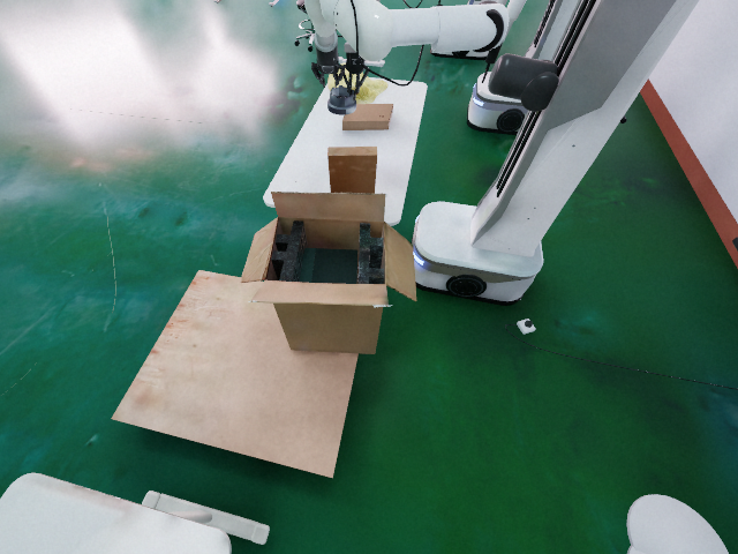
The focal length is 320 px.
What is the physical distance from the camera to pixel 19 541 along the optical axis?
0.70 meters

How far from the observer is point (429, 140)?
9.317 ft

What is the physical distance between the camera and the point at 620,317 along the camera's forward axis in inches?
75.26

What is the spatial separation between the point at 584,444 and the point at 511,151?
134.1cm

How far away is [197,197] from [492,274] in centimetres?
209.3

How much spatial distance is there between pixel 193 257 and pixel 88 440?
1.08m

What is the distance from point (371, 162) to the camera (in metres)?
1.16

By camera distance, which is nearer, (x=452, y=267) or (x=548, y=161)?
(x=548, y=161)

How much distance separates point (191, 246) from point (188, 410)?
3.726 ft

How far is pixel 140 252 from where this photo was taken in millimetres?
2012

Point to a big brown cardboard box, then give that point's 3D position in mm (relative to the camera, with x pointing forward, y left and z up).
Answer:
(340, 308), at (1173, 108, -115)

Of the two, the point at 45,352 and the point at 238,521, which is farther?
the point at 45,352

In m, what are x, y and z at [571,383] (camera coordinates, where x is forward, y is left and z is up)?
(1.680, -0.985, -0.524)

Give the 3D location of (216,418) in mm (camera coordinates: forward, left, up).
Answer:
(1328, 655, -602)

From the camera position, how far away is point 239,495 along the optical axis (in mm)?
1315

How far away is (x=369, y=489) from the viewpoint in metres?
1.36

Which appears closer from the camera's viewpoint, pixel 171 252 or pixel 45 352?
pixel 45 352

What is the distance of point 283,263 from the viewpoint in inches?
43.79
